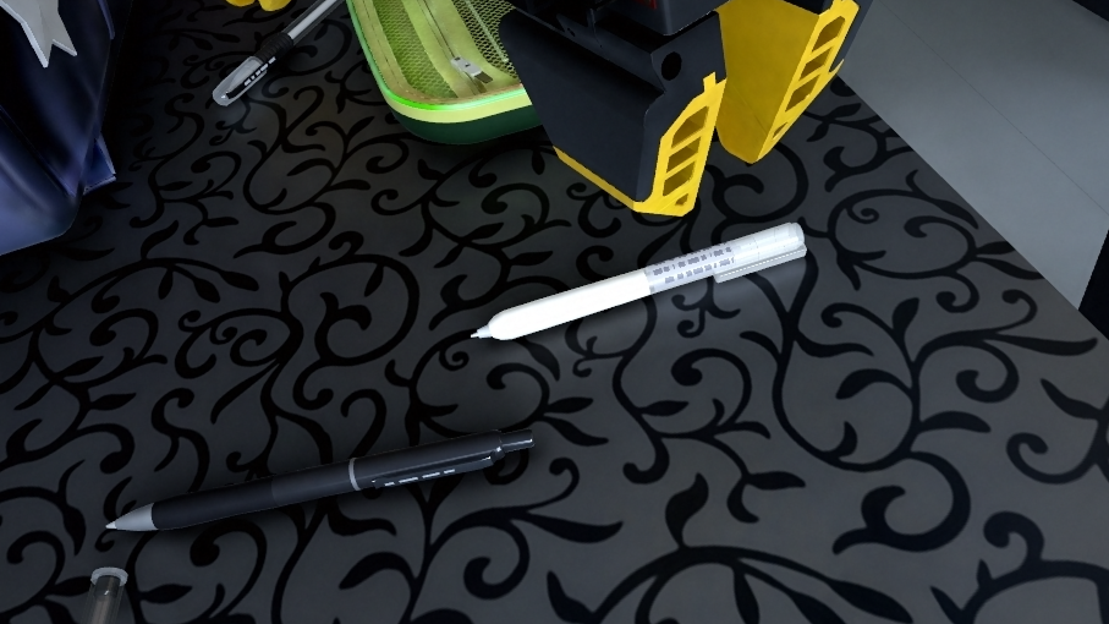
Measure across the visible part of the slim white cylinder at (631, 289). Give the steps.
Real size ~ 13.8 cm
Endpoints: (474, 337), (804, 237)
Size in the image = sqrt((804 - 474)**2 + (337 - 237)**2) = 345 px
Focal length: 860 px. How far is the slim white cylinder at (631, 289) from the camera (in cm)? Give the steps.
Distance from the camera = focal length * real size / size in the image = 860 * 13.8 / 345 = 34.4 cm
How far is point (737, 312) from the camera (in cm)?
34.0
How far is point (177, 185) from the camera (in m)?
0.450
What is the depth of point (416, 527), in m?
0.295
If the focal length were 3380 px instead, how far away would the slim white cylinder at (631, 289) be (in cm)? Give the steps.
Distance from the camera = focal length * real size / size in the image = 3380 * 13.8 / 345 = 135.2 cm
